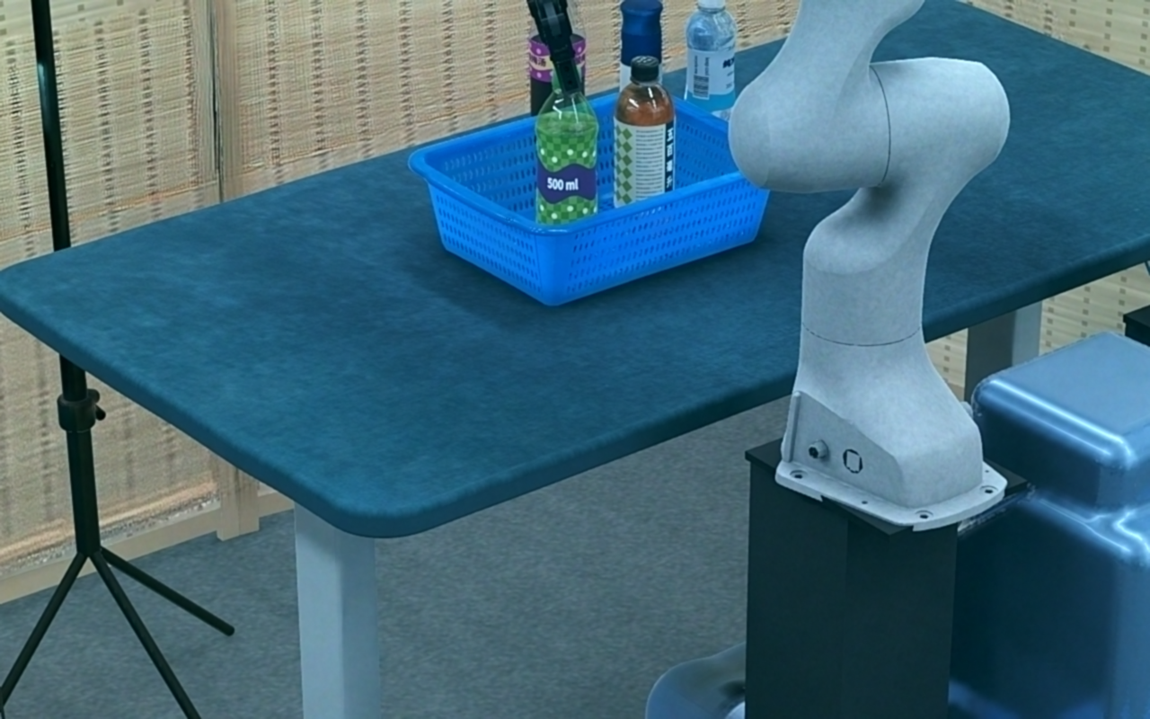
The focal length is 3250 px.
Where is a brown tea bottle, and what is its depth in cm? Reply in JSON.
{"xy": [638, 108], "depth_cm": 343.3}
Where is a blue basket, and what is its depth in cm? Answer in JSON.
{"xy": [490, 231], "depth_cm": 338.1}
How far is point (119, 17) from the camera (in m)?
4.129
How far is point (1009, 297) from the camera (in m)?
3.395
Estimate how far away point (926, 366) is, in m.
2.985
